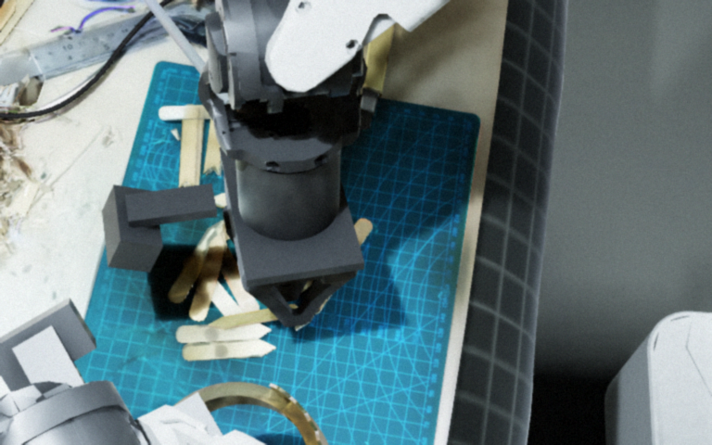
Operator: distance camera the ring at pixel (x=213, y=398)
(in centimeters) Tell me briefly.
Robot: That's 63.4 cm.
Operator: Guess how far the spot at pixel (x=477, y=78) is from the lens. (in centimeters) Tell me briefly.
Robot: I'd say 86.7 cm.
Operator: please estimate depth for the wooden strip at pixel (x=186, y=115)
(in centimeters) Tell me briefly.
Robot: It's roughly 82.8 cm from the lens.
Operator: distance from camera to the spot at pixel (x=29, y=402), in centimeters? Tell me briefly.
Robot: Roughly 42.0 cm.
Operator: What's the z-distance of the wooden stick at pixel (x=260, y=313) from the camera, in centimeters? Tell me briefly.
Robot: I'd say 77.2 cm.
